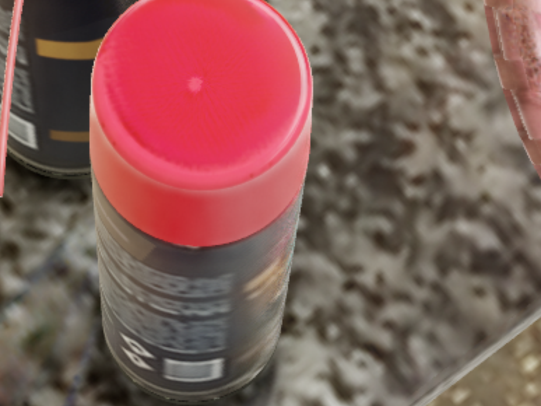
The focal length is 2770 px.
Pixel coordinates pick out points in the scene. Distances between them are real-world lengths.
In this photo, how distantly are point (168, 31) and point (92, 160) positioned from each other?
0.04 m

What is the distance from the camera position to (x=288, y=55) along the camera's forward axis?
2.098 ft

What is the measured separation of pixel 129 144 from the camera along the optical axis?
63.2 centimetres

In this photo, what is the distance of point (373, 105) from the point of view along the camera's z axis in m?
0.86

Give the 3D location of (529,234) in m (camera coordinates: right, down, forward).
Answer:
(0.079, 0.010, 0.846)

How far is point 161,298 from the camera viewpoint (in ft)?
2.36

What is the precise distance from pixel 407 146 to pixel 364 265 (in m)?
0.04

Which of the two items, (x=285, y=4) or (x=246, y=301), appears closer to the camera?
(x=246, y=301)

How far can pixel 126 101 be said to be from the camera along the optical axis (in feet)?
2.08

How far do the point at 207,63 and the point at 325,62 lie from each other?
0.23 metres

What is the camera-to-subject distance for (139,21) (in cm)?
64.1

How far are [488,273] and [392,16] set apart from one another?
8.8 centimetres

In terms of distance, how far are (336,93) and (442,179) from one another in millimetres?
43

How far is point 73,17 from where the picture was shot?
71.8 cm

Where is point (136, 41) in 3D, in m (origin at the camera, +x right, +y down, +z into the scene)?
(-0.031, -0.037, 0.639)

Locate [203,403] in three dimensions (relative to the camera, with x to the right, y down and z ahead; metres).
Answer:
(-0.020, 0.060, 0.825)

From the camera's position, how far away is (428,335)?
2.741 ft

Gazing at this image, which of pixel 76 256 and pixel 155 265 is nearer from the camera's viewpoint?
pixel 155 265

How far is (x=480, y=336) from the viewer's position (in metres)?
0.84

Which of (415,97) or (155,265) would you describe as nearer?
(155,265)
